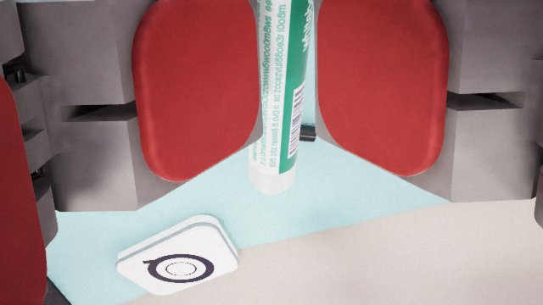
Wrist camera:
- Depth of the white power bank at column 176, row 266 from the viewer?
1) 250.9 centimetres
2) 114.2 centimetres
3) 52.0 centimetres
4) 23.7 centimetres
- 3
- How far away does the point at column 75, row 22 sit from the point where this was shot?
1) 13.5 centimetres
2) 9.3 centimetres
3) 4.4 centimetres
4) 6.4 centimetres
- 2
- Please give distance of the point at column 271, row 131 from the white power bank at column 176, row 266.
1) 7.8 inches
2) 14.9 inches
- 2
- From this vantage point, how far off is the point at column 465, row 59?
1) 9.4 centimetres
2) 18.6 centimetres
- 1
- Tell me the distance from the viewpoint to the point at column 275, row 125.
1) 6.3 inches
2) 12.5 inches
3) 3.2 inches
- 1
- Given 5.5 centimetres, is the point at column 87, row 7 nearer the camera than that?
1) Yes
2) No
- 2
